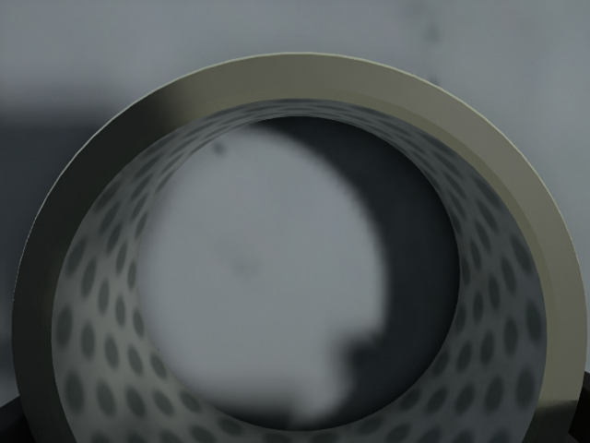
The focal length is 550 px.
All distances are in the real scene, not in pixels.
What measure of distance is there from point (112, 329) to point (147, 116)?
51 mm

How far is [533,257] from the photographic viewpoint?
0.082 metres

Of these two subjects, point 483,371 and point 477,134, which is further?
point 483,371

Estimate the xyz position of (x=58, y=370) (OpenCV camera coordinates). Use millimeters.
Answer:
(-37, 23, 86)

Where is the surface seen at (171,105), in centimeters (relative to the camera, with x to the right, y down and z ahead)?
(-1.8, -1.7, 7.9)

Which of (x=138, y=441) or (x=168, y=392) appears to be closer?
(x=138, y=441)

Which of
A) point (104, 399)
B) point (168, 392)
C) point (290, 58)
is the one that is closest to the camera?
point (290, 58)

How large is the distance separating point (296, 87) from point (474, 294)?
6.5cm

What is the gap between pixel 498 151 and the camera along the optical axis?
7.9 cm

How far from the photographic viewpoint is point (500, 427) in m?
0.093

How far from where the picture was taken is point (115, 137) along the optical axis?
0.261 ft

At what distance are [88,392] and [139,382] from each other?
0.021m

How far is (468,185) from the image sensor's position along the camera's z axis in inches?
3.64

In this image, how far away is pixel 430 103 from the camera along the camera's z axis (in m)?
0.079

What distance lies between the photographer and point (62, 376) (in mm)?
87

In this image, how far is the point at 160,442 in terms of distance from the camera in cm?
10.7

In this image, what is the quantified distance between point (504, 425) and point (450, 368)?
29 millimetres
